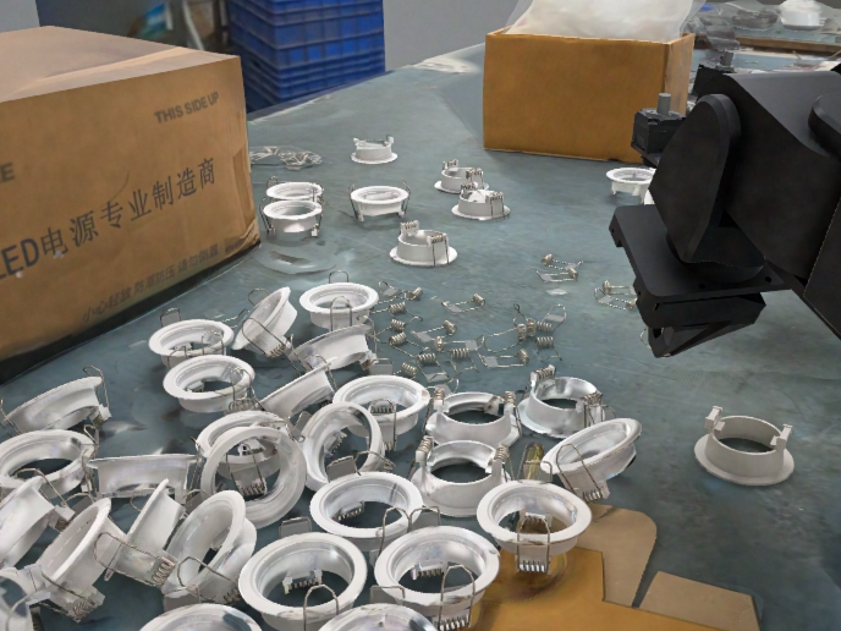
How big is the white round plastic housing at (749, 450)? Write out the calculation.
Actual span ≈ 5.9 cm
Edges: (700, 437), (793, 462)
Span in pixels = √((793 − 700)² + (462 − 437)²) = 96 px
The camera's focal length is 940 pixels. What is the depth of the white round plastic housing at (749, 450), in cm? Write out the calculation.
Distance = focal length × actual span / span in pixels = 940 × 5.9 / 96 = 57.8 cm
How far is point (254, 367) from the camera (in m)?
0.708
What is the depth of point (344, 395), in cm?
61.7
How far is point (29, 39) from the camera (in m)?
0.881
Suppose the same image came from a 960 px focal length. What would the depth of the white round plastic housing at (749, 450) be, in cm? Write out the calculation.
Distance = focal length × actual span / span in pixels = 960 × 5.9 / 96 = 59.0 cm
